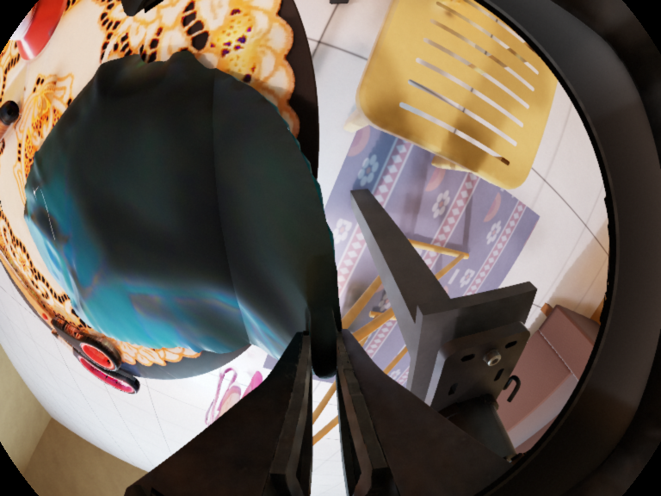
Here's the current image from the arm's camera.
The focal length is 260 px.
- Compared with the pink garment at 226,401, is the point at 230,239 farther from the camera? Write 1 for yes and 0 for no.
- 0
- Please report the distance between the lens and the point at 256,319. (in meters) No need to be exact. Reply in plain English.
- Roughly 0.15 m from the viewpoint.
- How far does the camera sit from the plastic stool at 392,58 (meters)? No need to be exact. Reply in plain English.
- It's about 0.29 m away.
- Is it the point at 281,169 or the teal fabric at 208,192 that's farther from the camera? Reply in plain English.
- The teal fabric at 208,192 is the farther one.
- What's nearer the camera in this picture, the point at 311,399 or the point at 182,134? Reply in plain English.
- The nearer one is the point at 311,399.
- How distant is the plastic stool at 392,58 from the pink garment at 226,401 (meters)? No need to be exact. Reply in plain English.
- About 0.59 m.
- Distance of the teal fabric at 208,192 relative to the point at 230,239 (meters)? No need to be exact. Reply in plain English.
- About 0.03 m.
